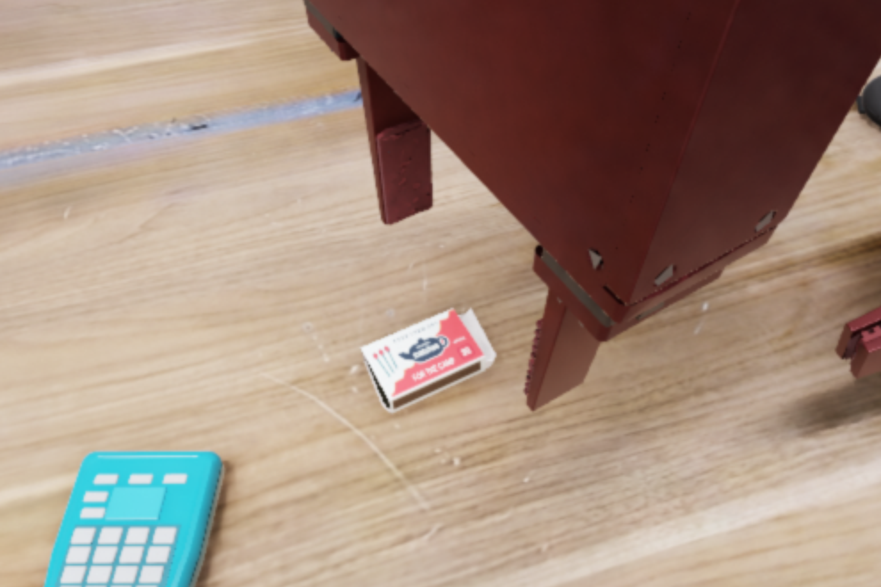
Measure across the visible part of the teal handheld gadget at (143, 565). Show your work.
True span: about 6.0 cm
Opposite edges: (55, 544), (197, 578)
Apparent span = sqrt((197 - 55)^2 + (578 - 544)^2) = 146 px
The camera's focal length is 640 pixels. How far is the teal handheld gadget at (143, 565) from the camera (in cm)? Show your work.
Distance = focal length * true span / apparent span = 640 * 6.0 / 146 = 26.3 cm
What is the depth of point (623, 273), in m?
0.115
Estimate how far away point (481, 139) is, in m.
0.138
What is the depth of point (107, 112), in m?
0.454
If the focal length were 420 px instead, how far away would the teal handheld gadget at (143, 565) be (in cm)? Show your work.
Distance = focal length * true span / apparent span = 420 * 6.0 / 146 = 17.3 cm
